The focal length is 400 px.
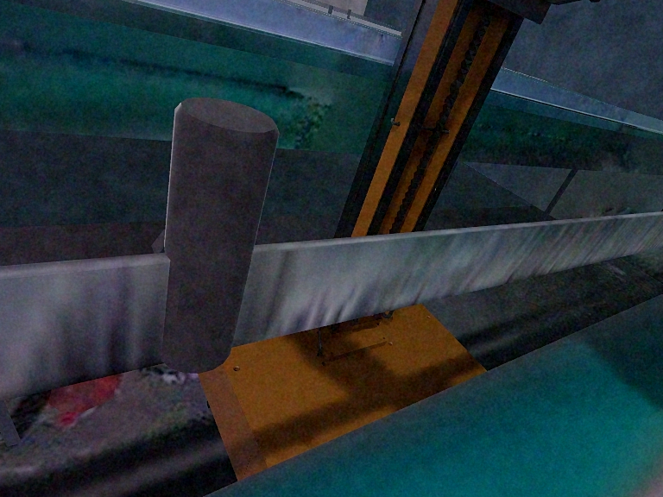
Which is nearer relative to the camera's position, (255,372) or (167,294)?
(167,294)

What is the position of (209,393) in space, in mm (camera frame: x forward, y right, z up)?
(839, -257, -304)

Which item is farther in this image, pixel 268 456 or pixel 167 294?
pixel 268 456

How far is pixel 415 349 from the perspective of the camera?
945mm

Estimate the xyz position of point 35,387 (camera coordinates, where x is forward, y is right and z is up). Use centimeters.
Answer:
(9.1, -6.7, -3.2)

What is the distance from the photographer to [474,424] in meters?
0.098

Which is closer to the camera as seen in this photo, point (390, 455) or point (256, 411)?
point (390, 455)

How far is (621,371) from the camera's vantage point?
0.129 m

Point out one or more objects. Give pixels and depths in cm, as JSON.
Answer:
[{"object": "grey rail", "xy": [301, 284], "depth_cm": 11.8}, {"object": "dark fitting", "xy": [218, 231], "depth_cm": 8.2}]

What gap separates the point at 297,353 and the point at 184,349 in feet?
2.478

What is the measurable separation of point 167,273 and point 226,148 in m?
0.035

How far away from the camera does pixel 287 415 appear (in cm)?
70.4

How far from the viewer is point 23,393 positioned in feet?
0.296

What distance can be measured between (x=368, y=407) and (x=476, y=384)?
696 mm

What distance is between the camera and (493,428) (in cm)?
9.6

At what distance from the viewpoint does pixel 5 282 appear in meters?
0.074

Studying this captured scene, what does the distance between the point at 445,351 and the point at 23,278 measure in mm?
984

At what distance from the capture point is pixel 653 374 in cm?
13.0
